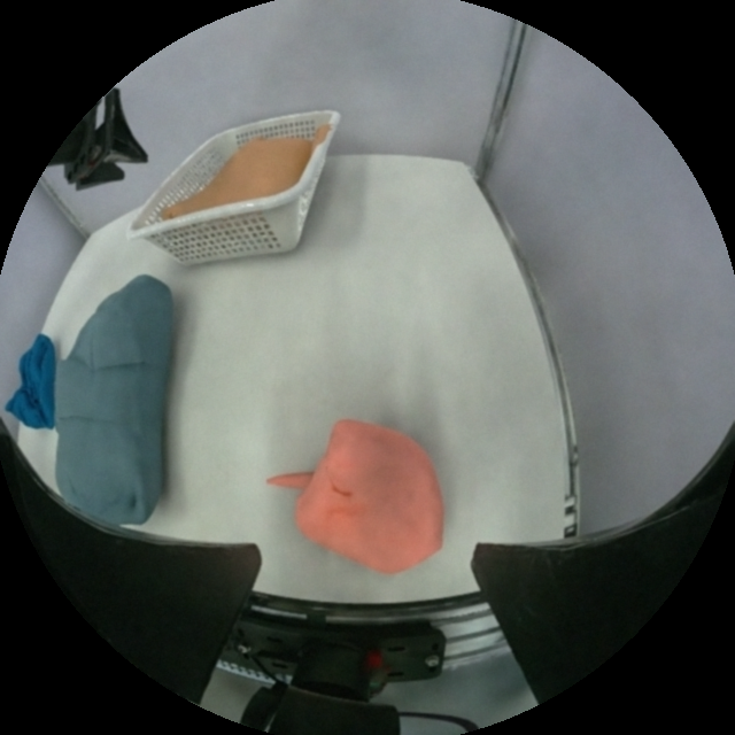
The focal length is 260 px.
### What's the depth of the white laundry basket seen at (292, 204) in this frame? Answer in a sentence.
The white laundry basket appears at a camera distance of 22.3 centimetres.

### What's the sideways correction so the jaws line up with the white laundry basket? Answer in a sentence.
The sideways correction needed to align the end effector with the white laundry basket is 7.6 centimetres left.

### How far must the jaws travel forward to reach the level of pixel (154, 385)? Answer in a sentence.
The forward offset of pixel (154, 385) from the gripper's fingertips along the gripper's pointing direction is 13.7 centimetres.

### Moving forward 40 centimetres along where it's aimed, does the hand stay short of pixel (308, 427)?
No.

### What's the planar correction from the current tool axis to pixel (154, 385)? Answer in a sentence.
The sideways and vertical offset from the gripper's axis to pixel (154, 385) is 22.4 centimetres left and 3.0 centimetres up.

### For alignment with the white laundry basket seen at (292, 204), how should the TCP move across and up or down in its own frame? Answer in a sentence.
The alignment correction needed for the white laundry basket seen at (292, 204) in the gripper frame is 7.6 centimetres left and 21.1 centimetres up.

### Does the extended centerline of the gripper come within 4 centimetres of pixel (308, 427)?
No.

